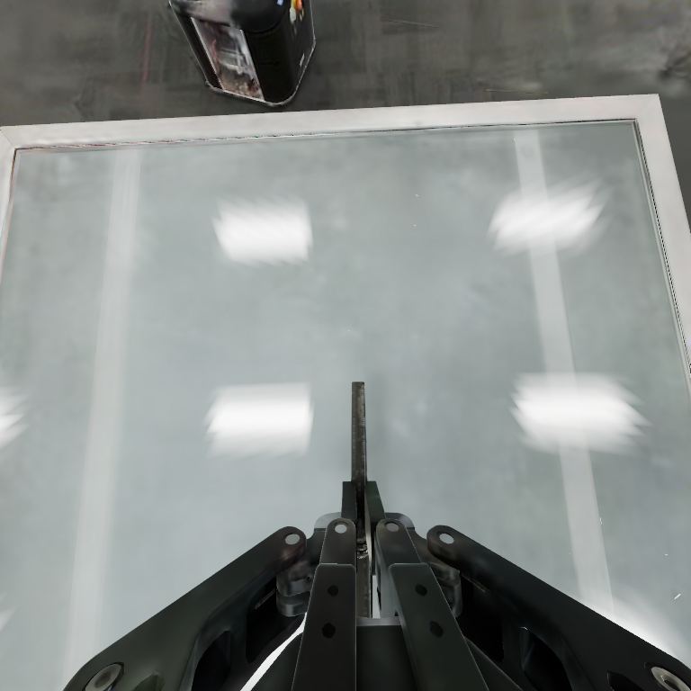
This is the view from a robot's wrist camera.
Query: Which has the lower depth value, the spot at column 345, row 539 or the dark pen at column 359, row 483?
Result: spot at column 345, row 539
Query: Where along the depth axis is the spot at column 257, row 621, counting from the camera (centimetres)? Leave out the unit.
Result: 7.4
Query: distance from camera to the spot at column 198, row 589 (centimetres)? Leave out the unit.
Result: 6.3
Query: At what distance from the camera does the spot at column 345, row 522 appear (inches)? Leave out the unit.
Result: 3.6
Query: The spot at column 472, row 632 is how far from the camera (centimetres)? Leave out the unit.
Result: 7.2
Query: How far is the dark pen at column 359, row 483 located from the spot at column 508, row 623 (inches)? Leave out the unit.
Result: 2.9
